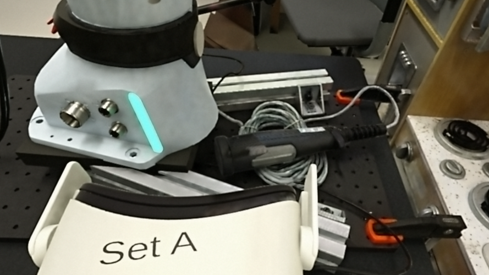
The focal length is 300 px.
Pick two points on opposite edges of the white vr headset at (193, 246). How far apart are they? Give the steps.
Actual size ≈ 19.4 cm
Endpoints: (28, 245), (317, 248)
Size in the image = √((317 - 28)² + (248 - 245)²) = 289 px
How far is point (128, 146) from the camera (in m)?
0.342
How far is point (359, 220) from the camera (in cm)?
36.8
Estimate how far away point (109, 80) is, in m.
0.287
